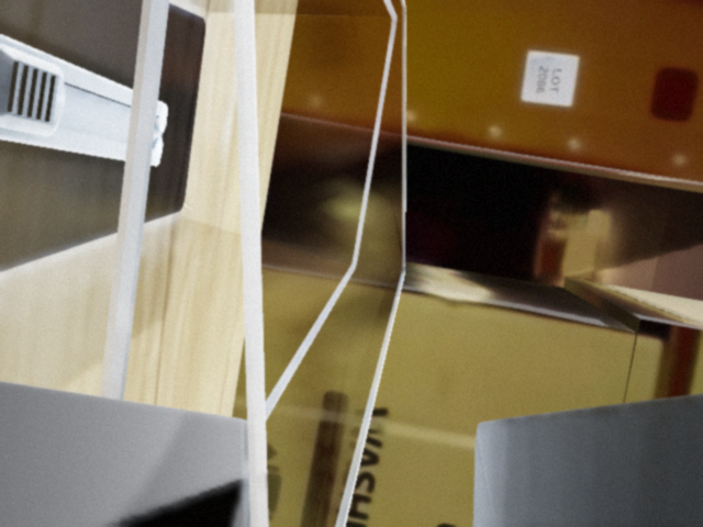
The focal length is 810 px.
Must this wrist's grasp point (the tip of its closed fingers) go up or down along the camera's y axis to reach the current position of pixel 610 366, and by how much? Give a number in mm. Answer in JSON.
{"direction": "down", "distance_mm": 107}

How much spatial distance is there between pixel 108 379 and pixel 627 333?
1.028 metres

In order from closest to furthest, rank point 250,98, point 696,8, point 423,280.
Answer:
1. point 250,98
2. point 696,8
3. point 423,280

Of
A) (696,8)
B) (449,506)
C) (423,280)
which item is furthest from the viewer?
(423,280)

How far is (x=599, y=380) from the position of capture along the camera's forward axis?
40.67 inches

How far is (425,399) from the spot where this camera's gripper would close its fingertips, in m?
0.988

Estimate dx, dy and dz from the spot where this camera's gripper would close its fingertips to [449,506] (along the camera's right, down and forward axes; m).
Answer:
(0.127, 0.294, 0.975)

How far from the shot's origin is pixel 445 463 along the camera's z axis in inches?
41.61

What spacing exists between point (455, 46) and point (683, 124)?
0.962 ft

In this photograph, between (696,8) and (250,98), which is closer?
(250,98)

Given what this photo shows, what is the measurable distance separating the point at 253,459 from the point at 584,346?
3.338ft

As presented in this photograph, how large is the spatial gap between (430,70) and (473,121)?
8.3 cm

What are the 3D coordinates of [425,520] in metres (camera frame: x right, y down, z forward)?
(0.097, 0.338, 1.066)

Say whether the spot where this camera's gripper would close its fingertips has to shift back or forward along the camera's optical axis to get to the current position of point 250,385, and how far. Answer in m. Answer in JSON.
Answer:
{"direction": "back", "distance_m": 0.018}

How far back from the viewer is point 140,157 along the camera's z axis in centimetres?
7.0

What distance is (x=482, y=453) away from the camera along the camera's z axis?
0.259 ft

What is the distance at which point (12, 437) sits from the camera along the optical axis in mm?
27

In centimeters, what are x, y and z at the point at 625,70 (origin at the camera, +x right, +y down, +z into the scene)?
(33.3, -23.4, 98.6)

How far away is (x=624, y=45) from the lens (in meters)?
0.984

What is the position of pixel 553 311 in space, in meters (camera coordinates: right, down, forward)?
(0.269, 0.064, 1.084)

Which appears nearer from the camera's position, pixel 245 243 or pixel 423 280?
pixel 245 243

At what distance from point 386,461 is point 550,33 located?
0.581 meters

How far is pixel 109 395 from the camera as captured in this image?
0.244 feet

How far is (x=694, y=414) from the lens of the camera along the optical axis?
35 mm

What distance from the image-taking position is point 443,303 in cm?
105.3

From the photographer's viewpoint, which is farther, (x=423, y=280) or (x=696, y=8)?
(x=423, y=280)

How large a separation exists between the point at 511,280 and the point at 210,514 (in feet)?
4.977
